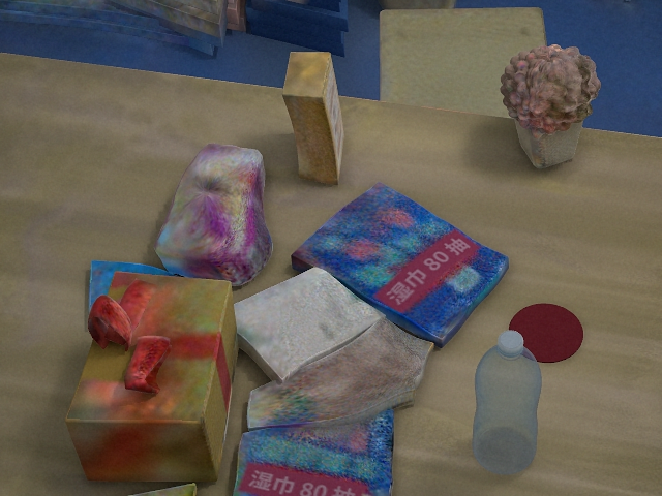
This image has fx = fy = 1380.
The translucent plastic bottle at (x=514, y=384) is how far from the camera, in meters?

1.5 m

What's the camera depth reading for the gold gift box at (x=174, y=379), in meters?

1.5 m

From this vantage point, how far off is the brownish flat packet at (x=334, y=390), in meters?

1.6 m

At what distance from the camera does the potted flowers at (x=554, y=114) appear, in meters?

1.8 m

distance from camera to the white flat packet at (x=297, y=323), in meters?

1.7 m

